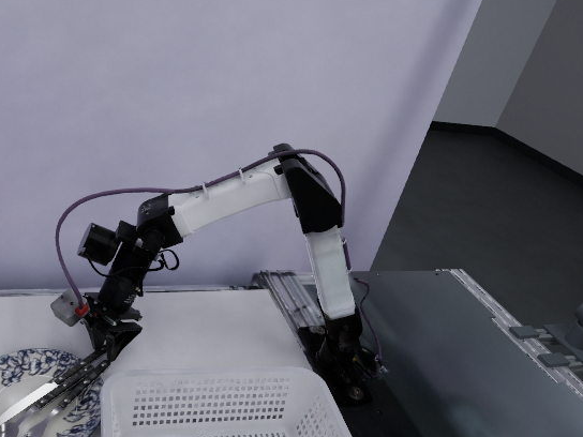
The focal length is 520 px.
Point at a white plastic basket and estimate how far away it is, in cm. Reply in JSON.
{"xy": [124, 433], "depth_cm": 80.0}
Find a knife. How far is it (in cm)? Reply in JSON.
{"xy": [18, 406], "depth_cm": 79.2}
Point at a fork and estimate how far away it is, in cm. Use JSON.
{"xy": [36, 434], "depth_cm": 76.4}
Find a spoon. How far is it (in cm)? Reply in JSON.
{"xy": [2, 435], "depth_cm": 75.8}
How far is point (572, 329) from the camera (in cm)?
122.4
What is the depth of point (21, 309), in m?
1.003
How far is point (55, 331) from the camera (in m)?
0.969
